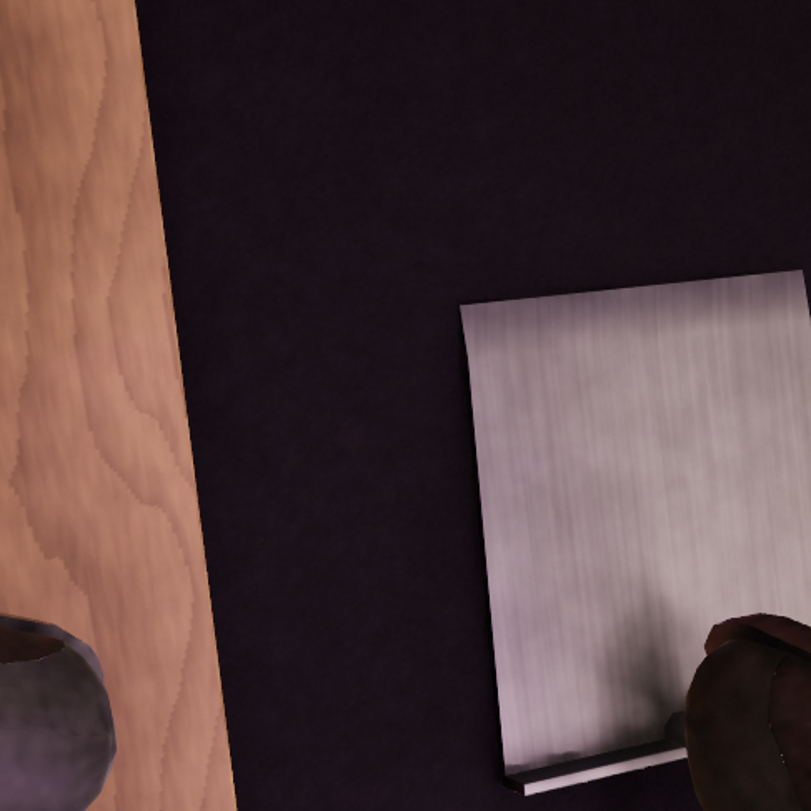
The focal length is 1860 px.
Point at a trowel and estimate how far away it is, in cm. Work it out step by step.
Position in the image: (695, 405)
Edge pixels: (631, 286), (674, 761)
Span in the image = √((674 − 631)² + (761 − 286)²) = 477 px
True span ≈ 7.3 cm
Distance from the camera = focal length × true span / span in the image = 1860 × 7.3 / 477 = 28.5 cm
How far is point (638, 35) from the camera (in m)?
0.28
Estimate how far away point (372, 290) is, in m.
0.27
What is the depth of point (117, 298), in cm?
21.4
